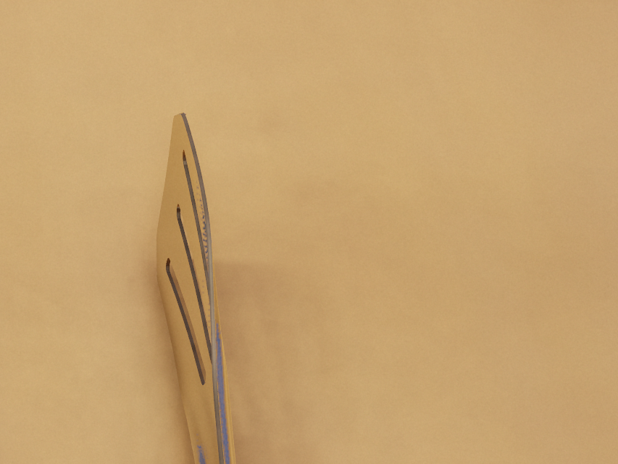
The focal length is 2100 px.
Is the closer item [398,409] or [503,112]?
[398,409]

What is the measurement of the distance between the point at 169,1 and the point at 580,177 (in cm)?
12.5

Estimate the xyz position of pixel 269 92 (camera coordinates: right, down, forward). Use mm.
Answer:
(-10, -35, 527)

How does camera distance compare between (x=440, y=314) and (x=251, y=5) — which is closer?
(x=440, y=314)

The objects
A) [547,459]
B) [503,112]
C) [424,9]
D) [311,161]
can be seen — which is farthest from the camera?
[424,9]

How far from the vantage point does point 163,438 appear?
407mm

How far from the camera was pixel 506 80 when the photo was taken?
54.9cm

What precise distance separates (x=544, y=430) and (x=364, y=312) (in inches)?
1.97

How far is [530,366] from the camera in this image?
0.44m

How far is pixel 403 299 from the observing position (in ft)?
1.50

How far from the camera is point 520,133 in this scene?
1.726 ft

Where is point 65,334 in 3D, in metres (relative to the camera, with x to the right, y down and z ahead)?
(-0.050, 0.021, 0.431)

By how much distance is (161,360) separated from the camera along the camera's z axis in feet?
1.40

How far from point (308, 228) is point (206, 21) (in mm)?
100

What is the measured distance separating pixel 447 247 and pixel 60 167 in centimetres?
9.1

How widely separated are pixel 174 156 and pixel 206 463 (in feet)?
0.26

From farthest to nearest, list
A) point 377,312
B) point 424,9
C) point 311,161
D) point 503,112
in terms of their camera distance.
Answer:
1. point 424,9
2. point 503,112
3. point 311,161
4. point 377,312

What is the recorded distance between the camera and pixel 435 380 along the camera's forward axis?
0.43 meters

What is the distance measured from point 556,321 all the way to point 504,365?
22 millimetres

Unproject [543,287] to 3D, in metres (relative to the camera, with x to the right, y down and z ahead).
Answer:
(0.052, 0.012, 0.468)

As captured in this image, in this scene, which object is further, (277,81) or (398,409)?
(277,81)

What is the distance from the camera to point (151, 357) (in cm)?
42.8

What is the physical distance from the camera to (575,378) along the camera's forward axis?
1.446ft
